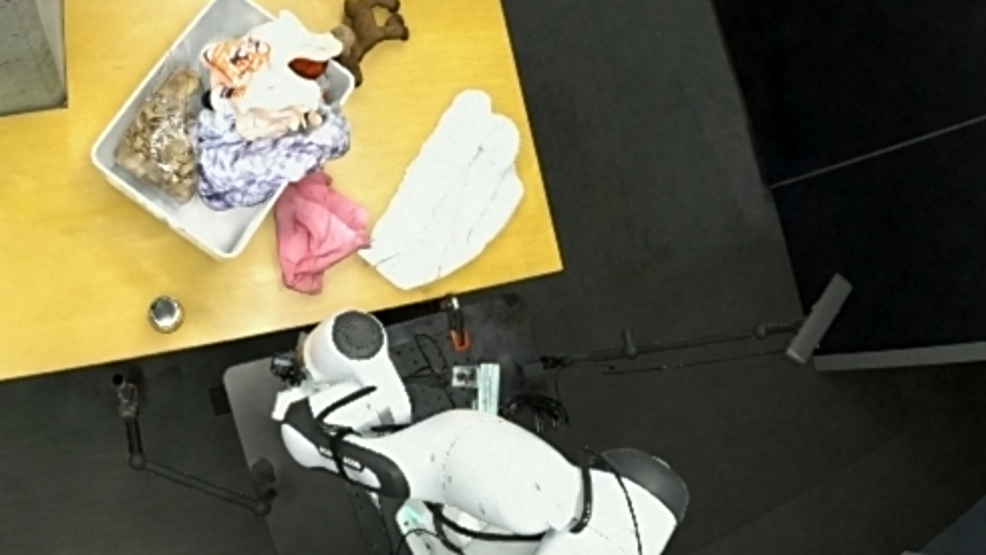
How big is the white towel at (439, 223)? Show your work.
Actual span ≈ 39.9 cm
Opposite edges: (398, 287), (507, 118)
Apparent span = √((507 − 398)² + (287 − 118)²) = 201 px
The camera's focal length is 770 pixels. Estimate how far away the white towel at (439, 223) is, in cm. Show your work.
Distance = focal length × actual span / apparent span = 770 × 39.9 / 201 = 152.9 cm
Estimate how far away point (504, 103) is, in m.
1.604
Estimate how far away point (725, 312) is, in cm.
267.3
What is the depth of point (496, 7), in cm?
164.9
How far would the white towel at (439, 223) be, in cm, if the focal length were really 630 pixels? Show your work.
Distance = focal length × actual span / apparent span = 630 × 39.9 / 201 = 125.1 cm
